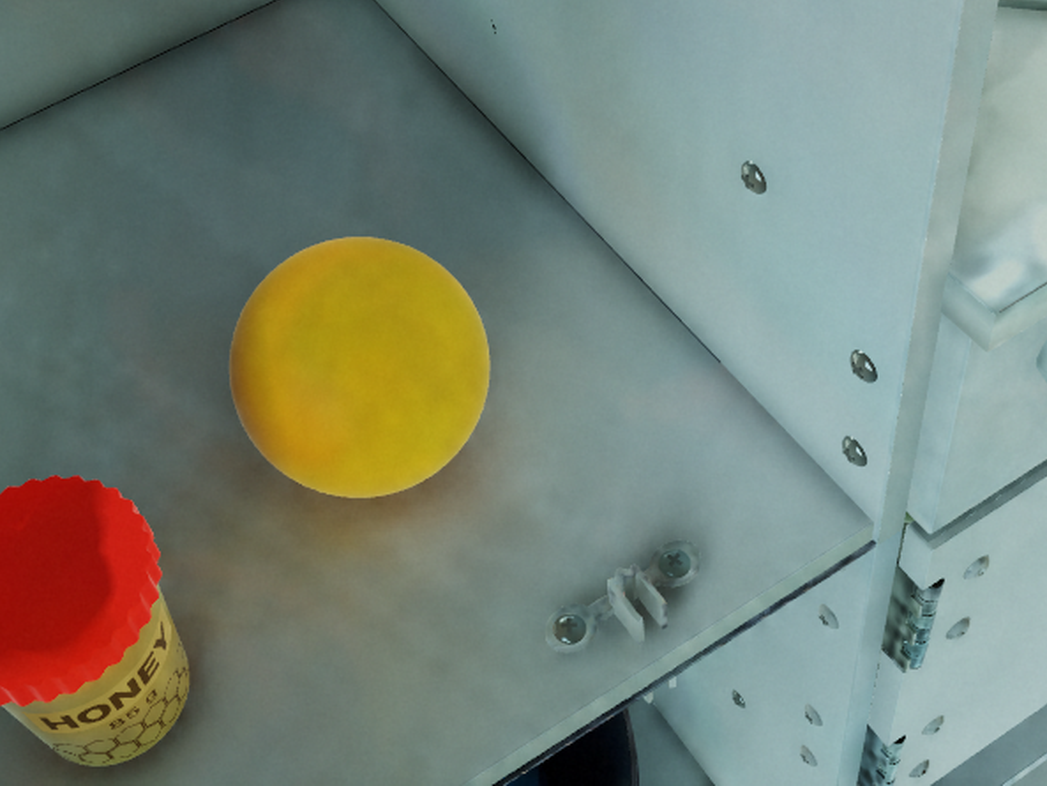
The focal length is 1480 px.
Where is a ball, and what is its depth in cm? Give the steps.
Position in the image: (350, 415)
Opposite edges: (359, 237), (359, 498)
Span in the image = 498 - 237 = 261 px
Actual span ≈ 6.1 cm
Depth = focal length * actual span / span in the image = 1480 * 6.1 / 261 = 34.6 cm
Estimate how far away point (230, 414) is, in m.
0.397
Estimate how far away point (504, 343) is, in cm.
40.0
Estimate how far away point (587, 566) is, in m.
0.353
